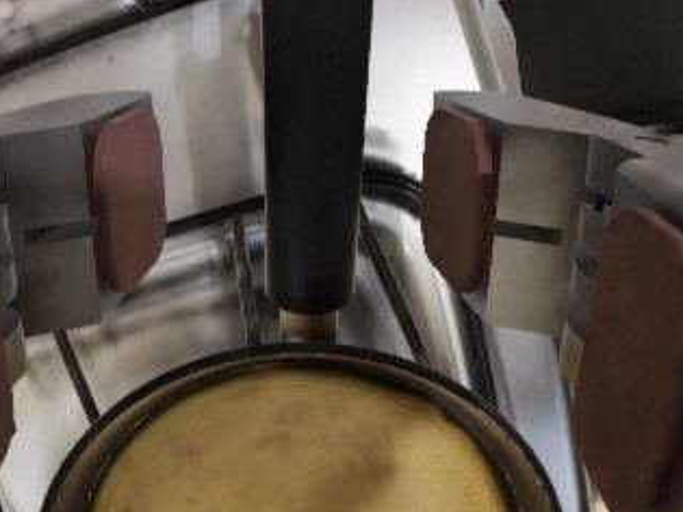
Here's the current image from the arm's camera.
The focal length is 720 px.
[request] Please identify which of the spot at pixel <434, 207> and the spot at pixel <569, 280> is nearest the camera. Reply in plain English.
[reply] The spot at pixel <569, 280>, it seems.
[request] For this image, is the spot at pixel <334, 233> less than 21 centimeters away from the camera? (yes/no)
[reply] yes
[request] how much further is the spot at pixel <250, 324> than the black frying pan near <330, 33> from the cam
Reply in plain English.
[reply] 6.8 centimeters farther.
